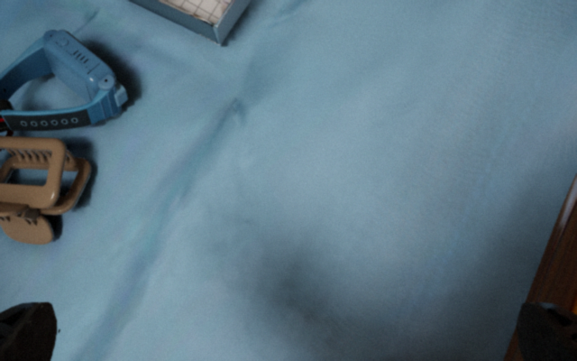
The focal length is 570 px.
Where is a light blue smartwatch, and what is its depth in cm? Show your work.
Pixel: (46, 52)
Edges: (61, 29), (64, 129)
Apparent span = sqrt((64 - 61)^2 + (129 - 29)^2) = 100 px
True span: about 5.5 cm
Depth = focal length * true span / apparent span = 570 * 5.5 / 100 = 31.4 cm
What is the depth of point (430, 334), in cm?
28.8
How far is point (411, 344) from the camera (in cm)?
28.4
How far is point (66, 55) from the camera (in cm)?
31.1
